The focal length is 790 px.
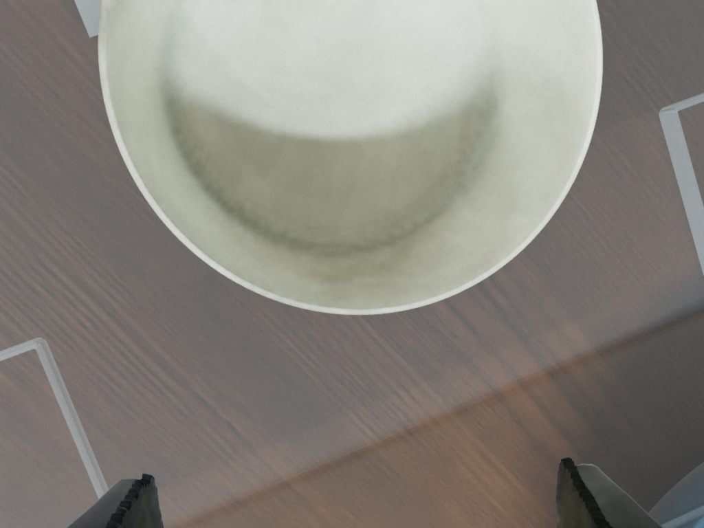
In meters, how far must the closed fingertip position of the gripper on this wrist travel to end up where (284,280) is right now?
0.099

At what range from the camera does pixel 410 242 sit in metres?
0.224

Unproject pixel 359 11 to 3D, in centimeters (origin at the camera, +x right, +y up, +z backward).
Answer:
(0.2, 7.2, -22.4)

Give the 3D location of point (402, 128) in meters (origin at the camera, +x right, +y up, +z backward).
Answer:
(0.015, 0.039, -0.230)

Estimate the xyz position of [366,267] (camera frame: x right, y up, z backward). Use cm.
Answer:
(0.4, -0.1, -21.4)

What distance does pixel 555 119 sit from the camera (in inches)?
8.06

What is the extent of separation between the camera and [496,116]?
0.229m

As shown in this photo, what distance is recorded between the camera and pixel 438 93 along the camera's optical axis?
0.231 m

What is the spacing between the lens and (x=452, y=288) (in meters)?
0.190

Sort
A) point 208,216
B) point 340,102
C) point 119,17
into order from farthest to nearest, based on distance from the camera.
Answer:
point 340,102, point 208,216, point 119,17

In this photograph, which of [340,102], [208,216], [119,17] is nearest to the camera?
[119,17]

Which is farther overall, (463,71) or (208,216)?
(463,71)

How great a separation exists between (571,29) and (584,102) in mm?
19

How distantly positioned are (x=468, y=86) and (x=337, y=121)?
0.041 meters

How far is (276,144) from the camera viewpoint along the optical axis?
0.732 ft

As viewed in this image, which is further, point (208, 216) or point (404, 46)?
point (404, 46)

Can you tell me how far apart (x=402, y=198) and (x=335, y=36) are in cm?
5.0

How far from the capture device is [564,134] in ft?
0.658

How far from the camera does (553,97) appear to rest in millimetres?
207

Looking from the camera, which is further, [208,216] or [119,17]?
[208,216]

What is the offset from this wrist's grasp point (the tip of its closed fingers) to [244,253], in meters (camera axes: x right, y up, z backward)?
(-0.027, 0.034, -0.098)

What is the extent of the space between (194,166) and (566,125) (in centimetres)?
10.0

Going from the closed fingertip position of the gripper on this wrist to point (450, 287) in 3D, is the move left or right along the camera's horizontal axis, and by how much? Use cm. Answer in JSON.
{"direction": "right", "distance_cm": 2.4}

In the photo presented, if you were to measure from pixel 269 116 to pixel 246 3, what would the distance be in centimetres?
3.2

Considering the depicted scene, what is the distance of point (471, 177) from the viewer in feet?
0.754
